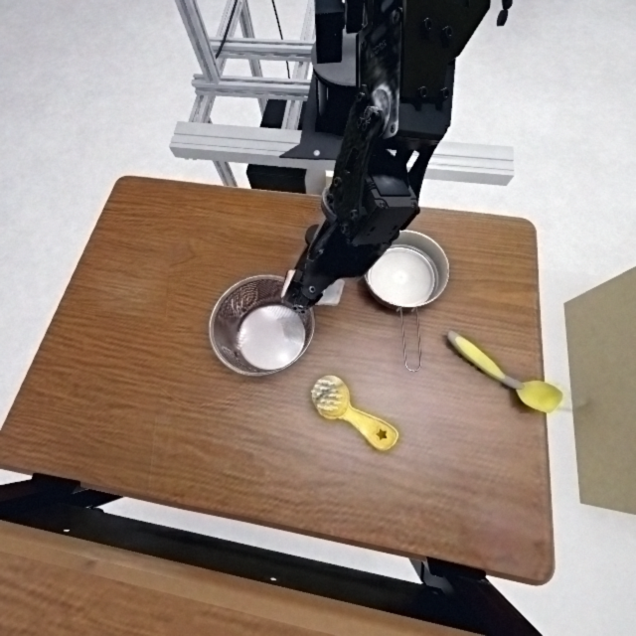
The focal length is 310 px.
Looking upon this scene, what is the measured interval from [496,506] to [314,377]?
0.223m

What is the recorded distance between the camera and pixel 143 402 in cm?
35.6

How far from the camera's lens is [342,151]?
0.549 ft

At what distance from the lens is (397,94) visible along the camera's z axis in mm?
133

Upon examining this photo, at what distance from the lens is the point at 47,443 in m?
0.347

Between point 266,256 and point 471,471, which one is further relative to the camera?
point 266,256

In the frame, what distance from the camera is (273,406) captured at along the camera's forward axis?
34.8 cm

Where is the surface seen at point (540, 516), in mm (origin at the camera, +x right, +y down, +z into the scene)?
(218, 195, 302)

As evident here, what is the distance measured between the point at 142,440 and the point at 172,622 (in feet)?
0.652

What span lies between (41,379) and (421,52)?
0.485 m

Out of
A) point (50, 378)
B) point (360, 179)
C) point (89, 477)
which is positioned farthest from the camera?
point (50, 378)

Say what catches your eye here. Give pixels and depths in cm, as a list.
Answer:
- round open container (266,347): 36.8 cm
- yellow brush (336,393): 34.1 cm
- silver metal container (412,278): 38.7 cm

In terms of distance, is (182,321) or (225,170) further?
(225,170)

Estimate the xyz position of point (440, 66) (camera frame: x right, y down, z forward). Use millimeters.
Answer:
(55, -112, 137)

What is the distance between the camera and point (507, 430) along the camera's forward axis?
32.8cm

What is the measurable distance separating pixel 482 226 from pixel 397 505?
13.99 inches

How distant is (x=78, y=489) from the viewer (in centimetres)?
33.5

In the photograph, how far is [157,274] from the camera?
0.409 m
